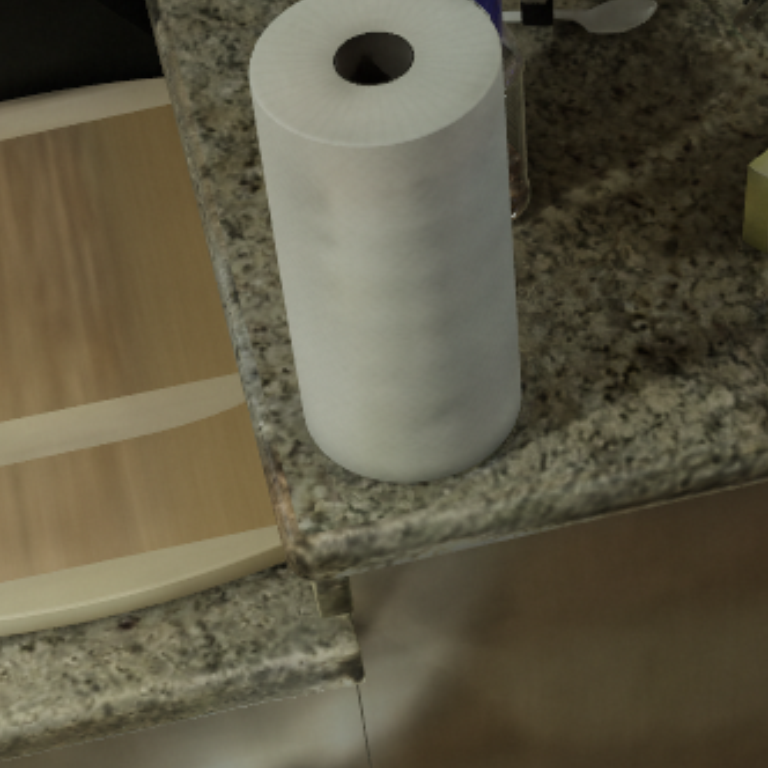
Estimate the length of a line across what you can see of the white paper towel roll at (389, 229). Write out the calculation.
Real size ≈ 13.3 cm
Edges: (275, 247), (510, 210)
Apparent size = sqrt((510 - 275)^2 + (247 - 210)^2) = 238 px
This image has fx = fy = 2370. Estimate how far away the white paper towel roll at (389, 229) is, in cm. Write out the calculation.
Distance = focal length * real size / apparent size = 2370 * 13.3 / 238 = 132.4 cm
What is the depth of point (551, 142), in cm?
160.7
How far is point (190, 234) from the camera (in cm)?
173.4
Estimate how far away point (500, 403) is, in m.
1.42
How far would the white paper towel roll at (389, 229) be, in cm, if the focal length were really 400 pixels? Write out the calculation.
Distance = focal length * real size / apparent size = 400 * 13.3 / 238 = 22.4 cm
